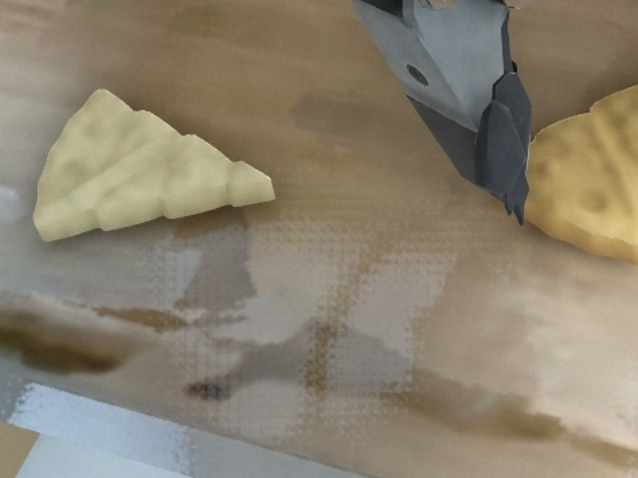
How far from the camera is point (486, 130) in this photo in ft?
0.771

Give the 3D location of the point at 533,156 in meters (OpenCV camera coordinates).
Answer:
(0.044, -0.017, 0.277)

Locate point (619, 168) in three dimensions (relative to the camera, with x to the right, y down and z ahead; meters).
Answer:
(0.060, -0.014, 0.270)

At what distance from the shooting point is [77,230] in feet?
0.954

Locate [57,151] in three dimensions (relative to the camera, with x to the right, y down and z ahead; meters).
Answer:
(-0.056, -0.019, 0.296)

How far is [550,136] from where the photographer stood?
28.0cm

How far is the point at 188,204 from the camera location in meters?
0.288

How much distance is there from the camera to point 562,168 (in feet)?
0.897

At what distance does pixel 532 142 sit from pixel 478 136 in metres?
0.047

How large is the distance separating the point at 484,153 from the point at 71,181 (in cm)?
9.6

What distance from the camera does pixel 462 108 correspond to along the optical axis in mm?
237

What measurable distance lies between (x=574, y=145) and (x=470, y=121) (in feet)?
0.148

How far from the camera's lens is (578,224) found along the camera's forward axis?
26.7 cm

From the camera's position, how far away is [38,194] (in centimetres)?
29.2

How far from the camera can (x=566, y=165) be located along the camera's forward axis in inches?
10.80

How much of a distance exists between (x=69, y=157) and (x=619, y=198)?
116 millimetres
